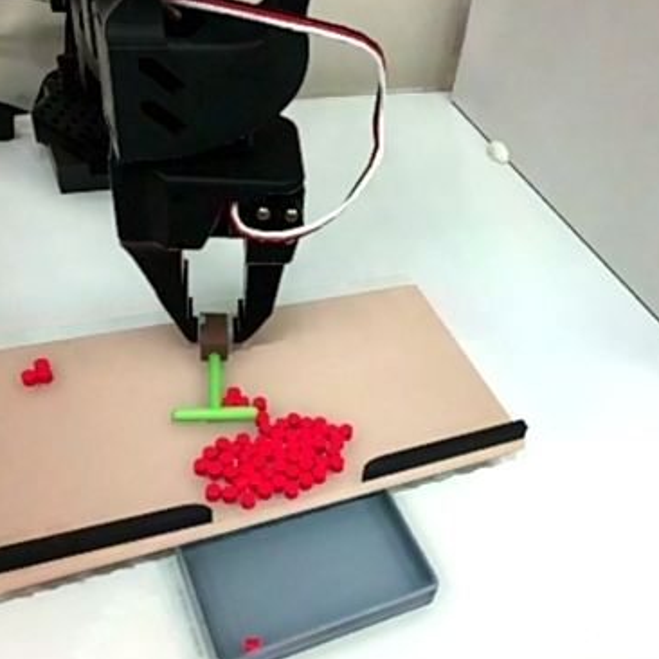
pixel [364, 569] depth (from camera): 29.5 cm
camera proximity pixel [294, 542] vs pixel [465, 42]: pixel [294, 542]
pixel [155, 542]–pixel [465, 42] distance: 44.9 cm
depth to pixel [283, 379]: 34.9 cm
distance camera to pixel [411, 370]: 36.0 cm
camera-to-pixel [306, 523] distance: 31.0 cm
estimated depth of pixel [155, 542]: 28.2 cm
estimated 3D distance, pixel [411, 370] to pixel [364, 569]: 10.0 cm
